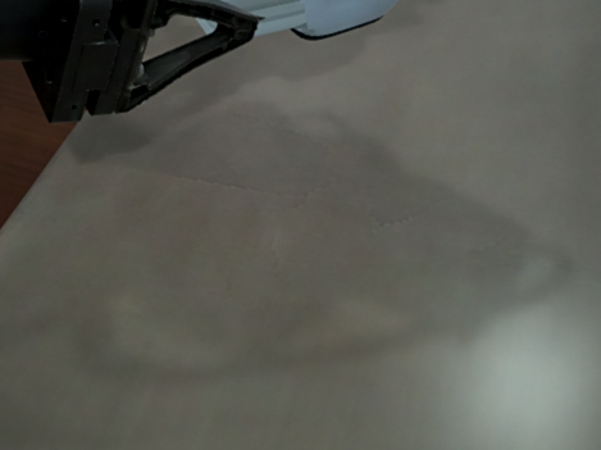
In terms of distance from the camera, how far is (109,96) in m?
0.347

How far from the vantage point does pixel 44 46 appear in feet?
1.091

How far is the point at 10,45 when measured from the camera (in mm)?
324

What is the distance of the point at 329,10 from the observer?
1.334 feet

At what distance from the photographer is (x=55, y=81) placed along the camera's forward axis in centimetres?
32.7
